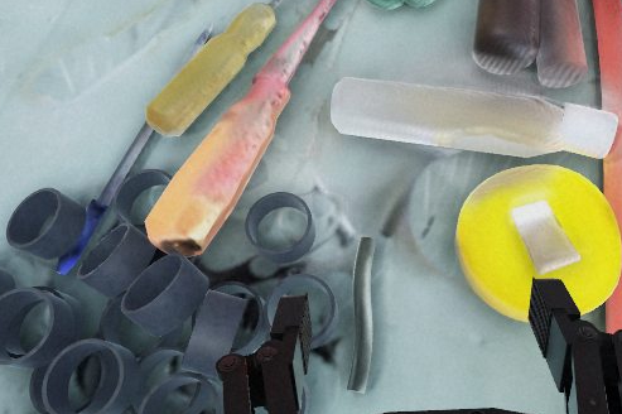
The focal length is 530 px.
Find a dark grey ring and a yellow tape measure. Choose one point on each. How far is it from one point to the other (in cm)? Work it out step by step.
Dark grey ring: pixel (287, 254), depth ≈ 23.2 cm
Yellow tape measure: pixel (496, 261), depth ≈ 20.8 cm
Difference in the image plane ≈ 8.7 cm
Depth difference = 23.2 - 20.8 = 2.4 cm
Distance = √(difference in the image plane² + depth difference²) = √(8.7² + 2.4²) = 9.0 cm
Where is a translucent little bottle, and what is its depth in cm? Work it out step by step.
Location: (409, 107)
Edges: (330, 105), (559, 129)
Size in the image = √((559 - 330)² + (129 - 105)²) = 230 px
Real size ≈ 10.6 cm
Distance = focal length × real size / size in the image = 530 × 10.6 / 230 = 24.4 cm
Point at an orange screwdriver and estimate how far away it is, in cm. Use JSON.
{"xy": [196, 224], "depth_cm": 21.3}
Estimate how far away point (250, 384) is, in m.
0.141
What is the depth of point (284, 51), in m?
0.265
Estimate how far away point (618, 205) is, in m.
0.242
